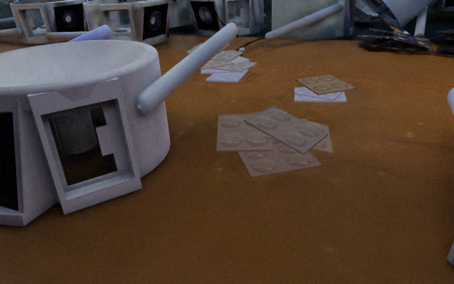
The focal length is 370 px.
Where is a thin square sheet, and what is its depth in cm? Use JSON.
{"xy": [314, 84], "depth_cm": 26.1}
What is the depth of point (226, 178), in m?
0.171
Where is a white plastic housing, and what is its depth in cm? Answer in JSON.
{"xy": [137, 117], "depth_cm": 16.5}
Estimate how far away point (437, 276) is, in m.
0.114
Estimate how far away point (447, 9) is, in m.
0.503
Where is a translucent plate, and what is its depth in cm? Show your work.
Position in the image: (301, 139)
Edges: (256, 113), (316, 144)
Span in pixels = √((316 − 256)² + (144 − 113)²) = 68 px
True span ≈ 3.5 cm
Distance = focal length × true span ÷ span in pixels = 370 × 3.5 ÷ 68 = 19.0 cm
